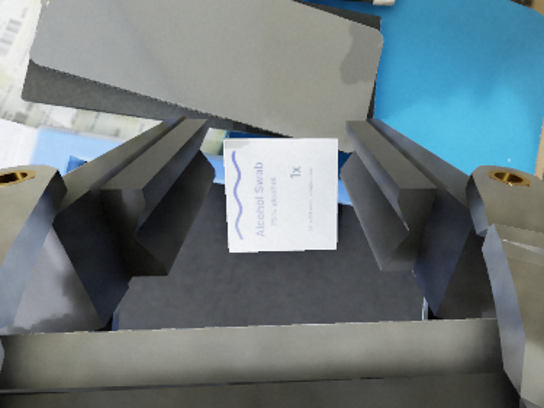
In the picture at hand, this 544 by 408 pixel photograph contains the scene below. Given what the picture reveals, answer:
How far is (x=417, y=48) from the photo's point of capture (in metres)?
0.156

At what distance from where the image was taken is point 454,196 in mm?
46

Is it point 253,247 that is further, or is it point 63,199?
point 253,247

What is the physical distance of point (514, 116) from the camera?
15.2 cm

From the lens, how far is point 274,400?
20mm

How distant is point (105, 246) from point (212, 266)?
0.082 meters

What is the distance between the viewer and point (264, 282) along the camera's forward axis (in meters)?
0.134

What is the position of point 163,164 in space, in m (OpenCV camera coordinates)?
(-0.023, -0.009, 0.064)

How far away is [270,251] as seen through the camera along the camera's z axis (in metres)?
0.136

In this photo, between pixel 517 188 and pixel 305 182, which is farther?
pixel 305 182

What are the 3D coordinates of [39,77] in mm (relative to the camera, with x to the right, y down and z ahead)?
(-109, -60, 146)

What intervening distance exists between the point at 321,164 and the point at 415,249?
0.242ft

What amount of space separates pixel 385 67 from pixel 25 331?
179mm

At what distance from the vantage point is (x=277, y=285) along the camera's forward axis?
13.4 cm

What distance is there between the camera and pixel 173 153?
0.070 metres

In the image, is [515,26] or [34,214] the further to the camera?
[515,26]

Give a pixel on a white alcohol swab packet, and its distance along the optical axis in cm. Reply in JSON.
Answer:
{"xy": [295, 192], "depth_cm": 12.8}
